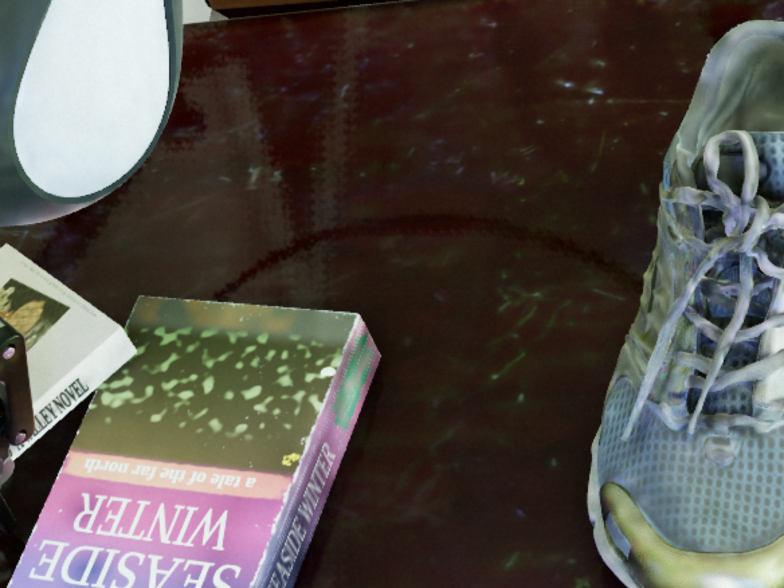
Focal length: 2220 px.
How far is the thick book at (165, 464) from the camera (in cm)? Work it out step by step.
Physical span ~ 11.4 cm
Edge pixels: (77, 431), (318, 523)
Apparent span = sqrt((318 - 77)**2 + (523 - 431)**2) = 258 px
Depth = focal length * physical span / apparent span = 2220 * 11.4 / 258 = 98.1 cm
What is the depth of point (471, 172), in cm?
104.0
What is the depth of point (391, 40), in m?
1.111
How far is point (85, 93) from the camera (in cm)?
68.6
